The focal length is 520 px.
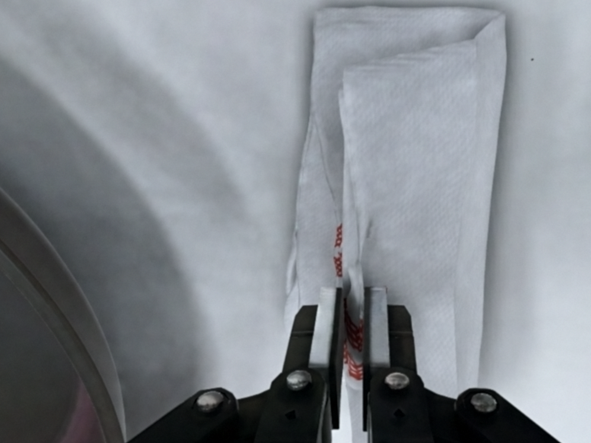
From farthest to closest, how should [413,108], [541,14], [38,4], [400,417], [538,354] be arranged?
[538,354] → [38,4] → [541,14] → [413,108] → [400,417]

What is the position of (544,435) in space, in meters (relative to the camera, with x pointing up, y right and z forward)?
(-0.043, 0.049, 0.098)

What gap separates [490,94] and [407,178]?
3.7cm

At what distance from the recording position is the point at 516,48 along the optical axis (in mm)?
172

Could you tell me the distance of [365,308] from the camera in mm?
142

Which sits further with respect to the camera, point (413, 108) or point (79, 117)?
point (79, 117)

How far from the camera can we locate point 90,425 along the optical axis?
26.4 cm

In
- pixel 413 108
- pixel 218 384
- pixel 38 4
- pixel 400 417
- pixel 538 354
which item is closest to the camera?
pixel 400 417

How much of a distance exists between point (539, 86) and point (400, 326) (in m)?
0.103

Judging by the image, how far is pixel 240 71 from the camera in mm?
189

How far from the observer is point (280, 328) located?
239 mm

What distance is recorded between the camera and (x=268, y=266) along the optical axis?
22.5 cm

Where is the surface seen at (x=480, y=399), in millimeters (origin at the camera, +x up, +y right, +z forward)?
(-38, 39, 106)

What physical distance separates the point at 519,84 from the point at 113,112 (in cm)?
14.8

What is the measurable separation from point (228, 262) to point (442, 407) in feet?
0.428

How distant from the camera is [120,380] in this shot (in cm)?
26.4

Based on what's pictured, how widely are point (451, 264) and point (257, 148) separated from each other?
0.085 meters

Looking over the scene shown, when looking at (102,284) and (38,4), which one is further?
(102,284)

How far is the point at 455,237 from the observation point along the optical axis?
0.160 m

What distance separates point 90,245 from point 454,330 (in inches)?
5.95

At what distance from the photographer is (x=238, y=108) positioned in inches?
7.70

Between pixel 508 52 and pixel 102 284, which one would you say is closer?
pixel 508 52

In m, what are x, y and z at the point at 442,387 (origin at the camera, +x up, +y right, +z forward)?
(-0.060, 0.053, 0.183)
